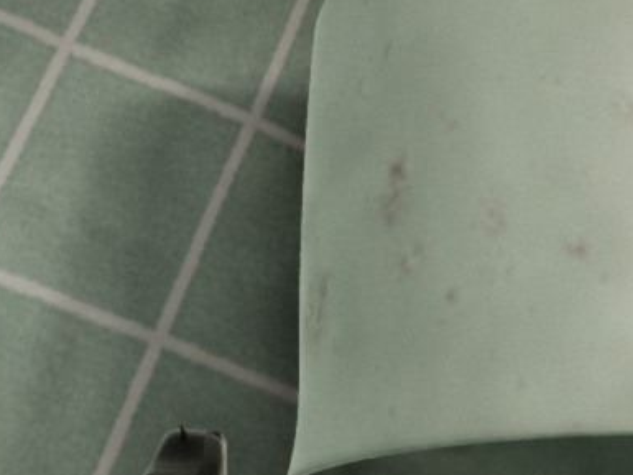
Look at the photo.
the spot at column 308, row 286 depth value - 159 mm
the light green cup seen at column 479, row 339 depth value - 133 mm
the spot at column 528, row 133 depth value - 142 mm
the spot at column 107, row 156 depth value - 196 mm
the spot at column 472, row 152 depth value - 143 mm
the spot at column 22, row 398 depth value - 182 mm
